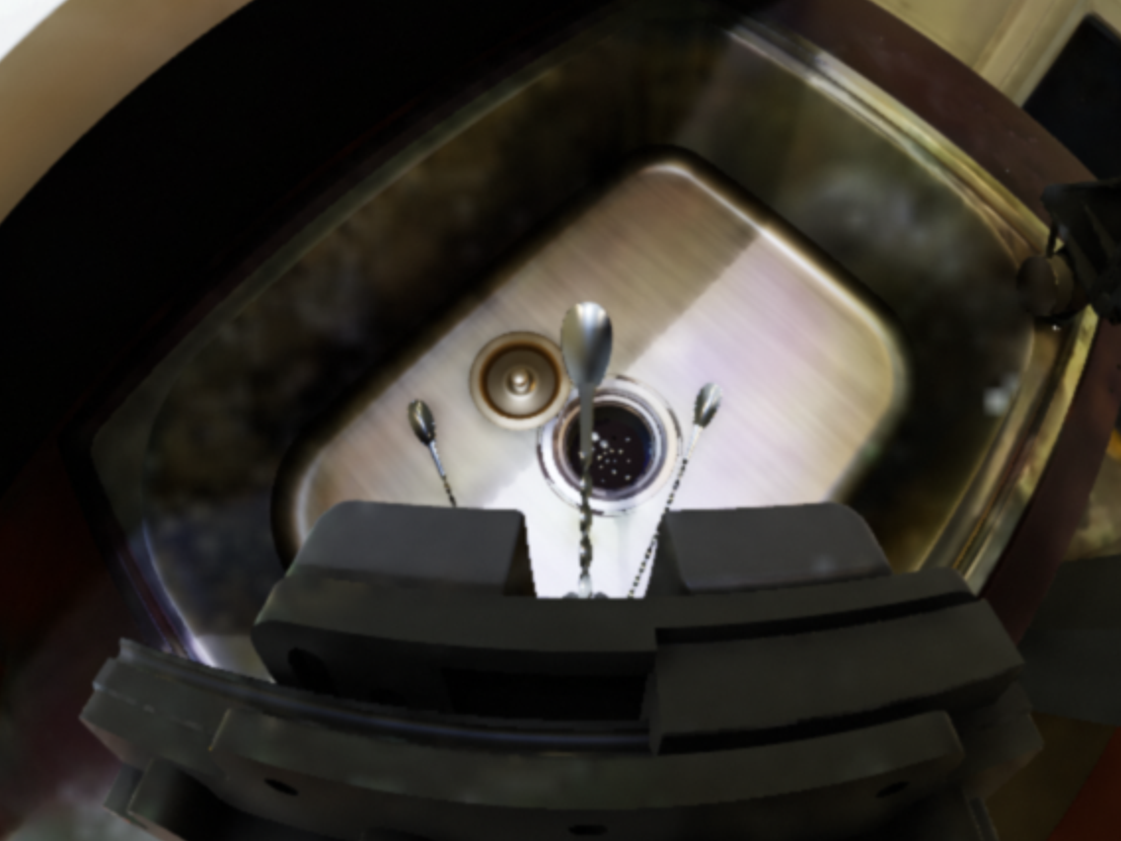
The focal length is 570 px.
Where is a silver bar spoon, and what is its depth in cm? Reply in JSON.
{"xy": [591, 318], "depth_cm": 22.1}
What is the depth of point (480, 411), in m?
0.436
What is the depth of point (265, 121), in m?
0.281
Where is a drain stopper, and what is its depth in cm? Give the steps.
Pixel: (531, 383)
Endpoints: (504, 333), (532, 428)
Size in the image = √((532 - 504)² + (428 - 333)²) = 99 px
Physical size ≈ 8.1 cm
Distance from the camera = focal length · physical size / size in the image = 570 · 8.1 / 99 = 46.6 cm
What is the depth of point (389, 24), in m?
0.300
